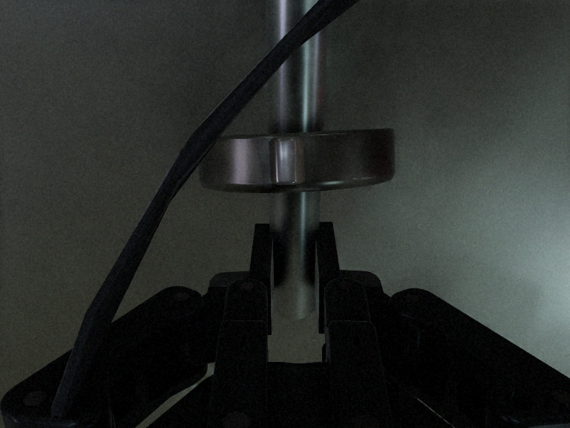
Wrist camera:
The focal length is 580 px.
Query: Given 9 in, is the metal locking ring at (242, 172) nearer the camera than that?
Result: Yes.
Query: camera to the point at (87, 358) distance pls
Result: 4.9 in.
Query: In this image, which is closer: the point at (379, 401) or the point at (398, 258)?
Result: The point at (379, 401).
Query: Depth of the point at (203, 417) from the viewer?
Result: 5.0 in.
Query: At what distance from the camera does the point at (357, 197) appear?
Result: 12.0 in.
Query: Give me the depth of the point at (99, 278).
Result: 12.9 in.
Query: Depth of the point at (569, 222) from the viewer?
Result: 12.3 in.
